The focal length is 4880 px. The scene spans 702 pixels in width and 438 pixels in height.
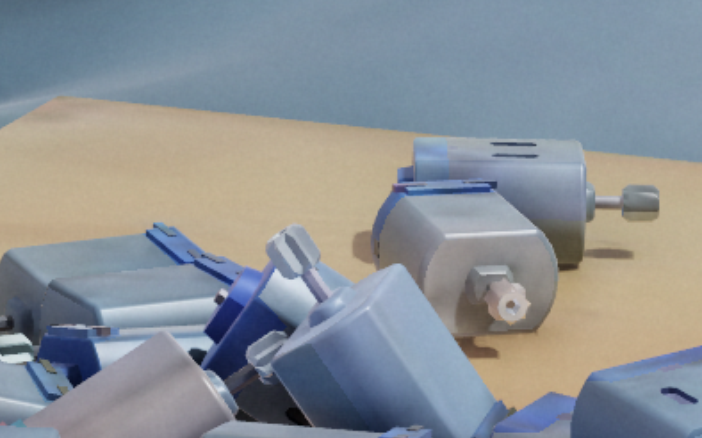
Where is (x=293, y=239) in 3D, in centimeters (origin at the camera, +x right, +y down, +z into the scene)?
(-0.6, 0.2, 54.4)

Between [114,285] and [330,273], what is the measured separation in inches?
1.69

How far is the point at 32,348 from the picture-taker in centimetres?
59.3

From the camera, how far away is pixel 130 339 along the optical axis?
0.57 m

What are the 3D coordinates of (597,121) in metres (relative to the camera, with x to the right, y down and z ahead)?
(0.039, -0.015, 0.774)

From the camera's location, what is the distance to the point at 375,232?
0.66 meters

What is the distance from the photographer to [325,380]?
540 millimetres

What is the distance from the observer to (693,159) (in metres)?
0.77

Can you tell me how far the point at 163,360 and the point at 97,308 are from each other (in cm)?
4.5

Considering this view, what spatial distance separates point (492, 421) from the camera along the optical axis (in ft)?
1.80

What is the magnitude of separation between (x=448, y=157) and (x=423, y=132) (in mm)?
101

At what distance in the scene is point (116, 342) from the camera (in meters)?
0.57

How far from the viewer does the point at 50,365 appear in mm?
571

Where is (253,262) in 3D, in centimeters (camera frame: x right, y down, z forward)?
(-1.3, 0.6, 67.7)

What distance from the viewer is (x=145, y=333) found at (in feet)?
1.88

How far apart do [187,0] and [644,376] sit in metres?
0.35
